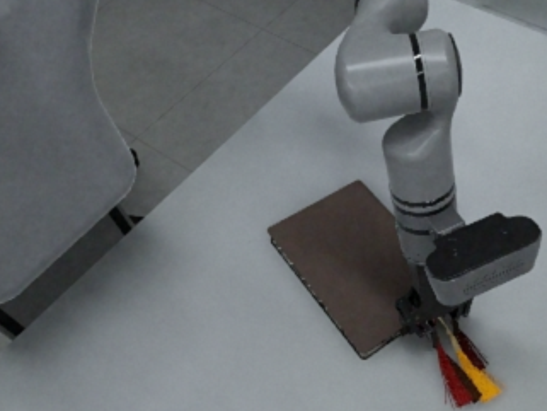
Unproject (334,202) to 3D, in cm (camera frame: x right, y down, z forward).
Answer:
(8.1, -0.4, 82.3)

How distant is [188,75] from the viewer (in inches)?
87.04

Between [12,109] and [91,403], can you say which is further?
[91,403]

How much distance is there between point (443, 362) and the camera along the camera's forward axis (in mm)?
673

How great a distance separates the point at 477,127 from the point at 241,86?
134.8cm

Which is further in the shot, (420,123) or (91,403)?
(91,403)

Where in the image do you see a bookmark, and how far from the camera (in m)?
(454, 382), 0.658 m

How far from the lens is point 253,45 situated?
2245mm

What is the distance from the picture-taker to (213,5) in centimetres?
241.2

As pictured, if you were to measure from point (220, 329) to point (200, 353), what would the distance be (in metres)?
0.037

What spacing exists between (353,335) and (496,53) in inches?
20.62

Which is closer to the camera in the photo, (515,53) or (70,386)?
(70,386)

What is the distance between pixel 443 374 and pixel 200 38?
73.52 inches

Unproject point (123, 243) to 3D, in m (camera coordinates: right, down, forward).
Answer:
(-0.195, 0.051, 0.874)

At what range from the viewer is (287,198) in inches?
34.03

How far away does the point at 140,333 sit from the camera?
78.6cm

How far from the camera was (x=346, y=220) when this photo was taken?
0.802 metres

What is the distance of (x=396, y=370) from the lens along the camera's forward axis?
2.255 feet
